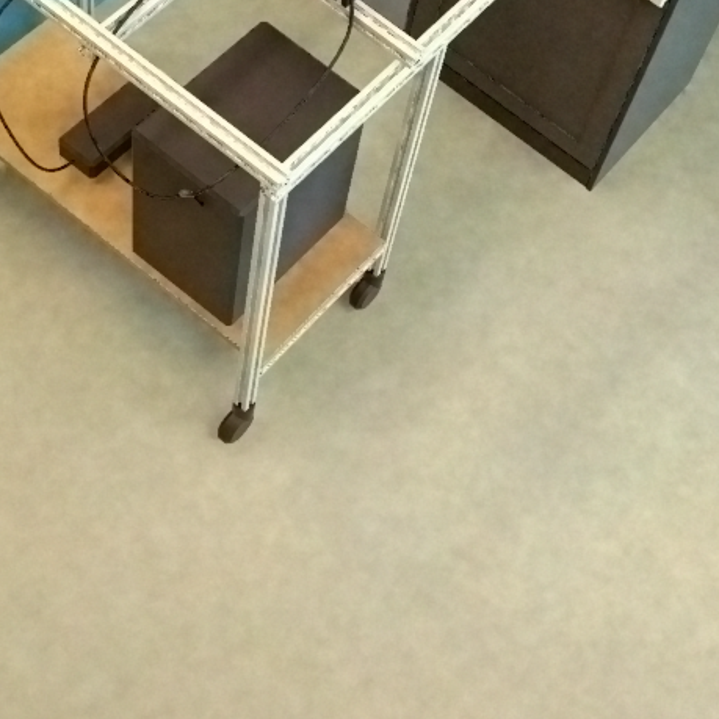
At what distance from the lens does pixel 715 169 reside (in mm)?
2302

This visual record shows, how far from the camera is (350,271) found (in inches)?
76.72

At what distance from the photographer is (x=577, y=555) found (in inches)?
78.87

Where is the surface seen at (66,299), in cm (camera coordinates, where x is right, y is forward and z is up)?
(-38.1, 207.7, 7.9)

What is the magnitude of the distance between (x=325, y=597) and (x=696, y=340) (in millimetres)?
640

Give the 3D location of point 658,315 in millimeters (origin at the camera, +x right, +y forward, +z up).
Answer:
(420, 2176, 61)

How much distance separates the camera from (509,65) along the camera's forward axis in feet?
7.12

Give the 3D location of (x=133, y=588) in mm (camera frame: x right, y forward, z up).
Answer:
(-267, 1919, -271)

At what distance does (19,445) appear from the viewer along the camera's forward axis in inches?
78.00

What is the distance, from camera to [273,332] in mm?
1898

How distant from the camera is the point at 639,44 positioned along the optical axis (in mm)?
1961

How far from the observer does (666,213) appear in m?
2.25

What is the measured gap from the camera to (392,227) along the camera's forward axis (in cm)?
195.9
